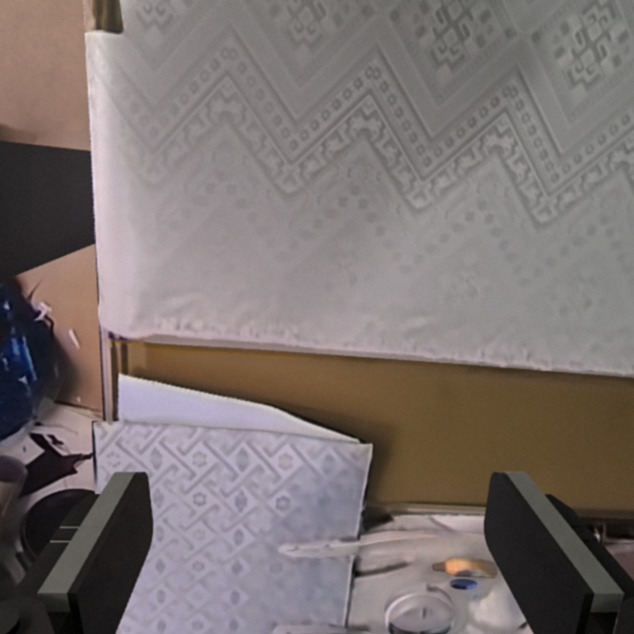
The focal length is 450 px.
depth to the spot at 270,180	37.0 centimeters
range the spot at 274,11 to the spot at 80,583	37.4 centimeters
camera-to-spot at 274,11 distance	33.5 centimeters
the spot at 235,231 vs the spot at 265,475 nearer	The spot at 235,231
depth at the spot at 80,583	7.5 centimeters
